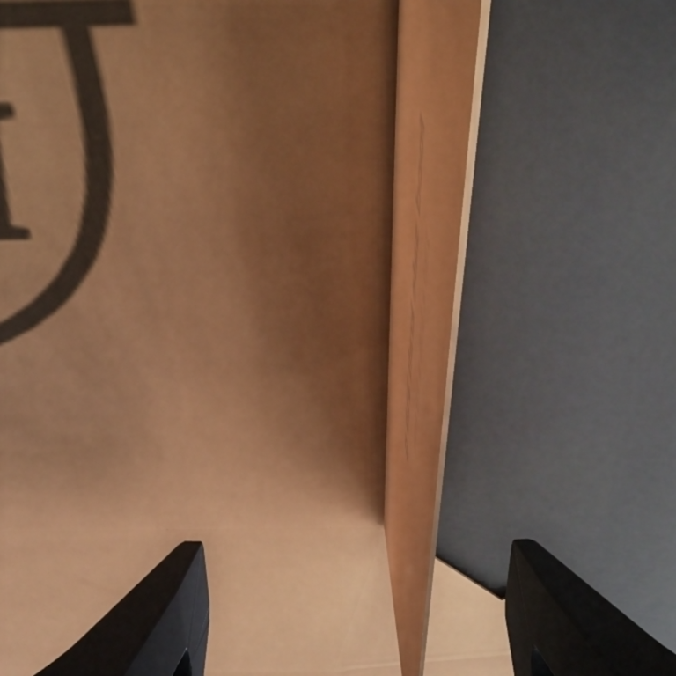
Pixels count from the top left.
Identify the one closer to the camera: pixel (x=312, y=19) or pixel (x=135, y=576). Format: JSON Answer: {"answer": "pixel (x=312, y=19)"}
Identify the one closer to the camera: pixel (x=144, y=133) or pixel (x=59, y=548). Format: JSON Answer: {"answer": "pixel (x=144, y=133)"}
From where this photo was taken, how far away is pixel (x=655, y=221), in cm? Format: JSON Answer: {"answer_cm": 9.2}
